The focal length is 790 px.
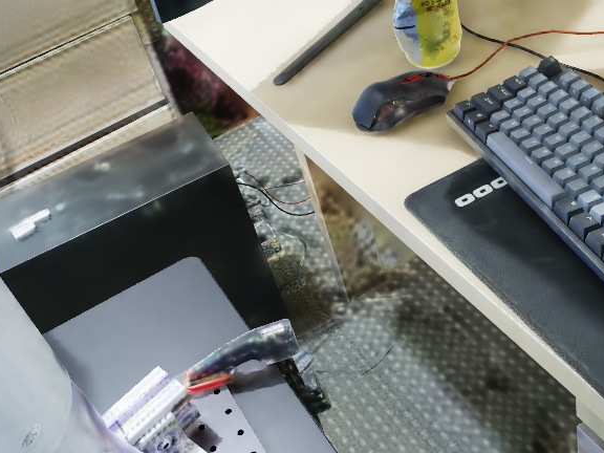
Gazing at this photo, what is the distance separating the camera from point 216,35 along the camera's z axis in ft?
3.785

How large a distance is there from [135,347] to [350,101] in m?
0.389

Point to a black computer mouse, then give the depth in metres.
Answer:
(411, 92), 0.860 metres

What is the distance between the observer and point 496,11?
1005 millimetres

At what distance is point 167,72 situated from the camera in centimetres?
219.5

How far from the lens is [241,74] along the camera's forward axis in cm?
104.8

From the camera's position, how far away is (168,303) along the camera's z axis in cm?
78.6

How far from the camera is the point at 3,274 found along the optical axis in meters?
1.407

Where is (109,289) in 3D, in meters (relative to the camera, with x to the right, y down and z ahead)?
(-0.372, 0.123, 1.516)

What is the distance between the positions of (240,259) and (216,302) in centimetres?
83.7

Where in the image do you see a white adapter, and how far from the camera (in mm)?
(22, 233), 1459 mm

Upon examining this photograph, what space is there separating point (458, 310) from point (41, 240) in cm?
85.8

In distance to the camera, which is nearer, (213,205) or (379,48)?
(379,48)

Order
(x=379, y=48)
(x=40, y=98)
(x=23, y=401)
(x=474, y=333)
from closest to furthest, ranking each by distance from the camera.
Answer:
(x=23, y=401), (x=379, y=48), (x=474, y=333), (x=40, y=98)

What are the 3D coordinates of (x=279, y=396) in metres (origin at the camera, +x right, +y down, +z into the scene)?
(-0.019, 0.145, 0.667)

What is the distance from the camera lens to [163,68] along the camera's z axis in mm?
2183

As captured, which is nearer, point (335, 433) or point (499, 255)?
point (499, 255)

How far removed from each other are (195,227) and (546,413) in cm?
74.2

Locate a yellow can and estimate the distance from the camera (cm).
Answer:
(425,42), 91.3 cm

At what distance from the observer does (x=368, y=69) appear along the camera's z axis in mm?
978
